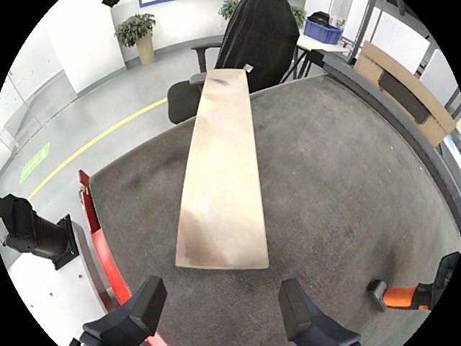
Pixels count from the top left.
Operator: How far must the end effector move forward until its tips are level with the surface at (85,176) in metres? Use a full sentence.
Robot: In the gripper's forward direction, the gap from the tips to the surface at (85,176) measures 0.217 m.
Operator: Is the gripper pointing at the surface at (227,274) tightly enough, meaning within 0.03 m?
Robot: no
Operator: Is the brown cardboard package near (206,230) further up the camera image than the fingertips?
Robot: Yes.
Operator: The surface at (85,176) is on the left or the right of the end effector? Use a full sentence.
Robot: To bring the tool in line with the surface at (85,176), nudge it left.
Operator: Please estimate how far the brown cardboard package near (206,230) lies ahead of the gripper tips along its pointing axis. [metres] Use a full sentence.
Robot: Along the gripper's pointing direction, the brown cardboard package near (206,230) lies ahead of the fingertips by 0.007 m.
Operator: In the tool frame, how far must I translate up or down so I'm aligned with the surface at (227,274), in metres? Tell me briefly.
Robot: It's 0.080 m down.
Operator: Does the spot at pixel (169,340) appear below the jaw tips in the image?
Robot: Yes.
